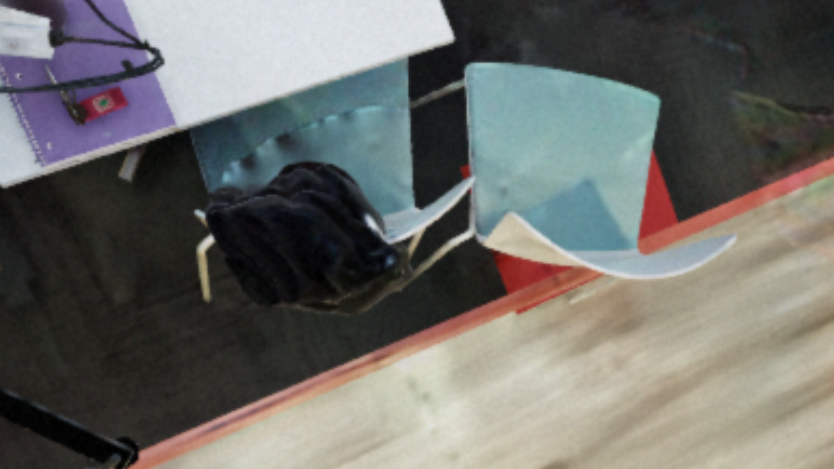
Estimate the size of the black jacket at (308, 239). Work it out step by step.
Real size ≈ 24.6 cm
Edges: (232, 278), (373, 208)
Size in pixels = √((373 - 232)² + (278 - 208)²) = 157 px
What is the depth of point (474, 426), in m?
2.047
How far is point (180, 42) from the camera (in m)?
1.149
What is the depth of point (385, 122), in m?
1.503
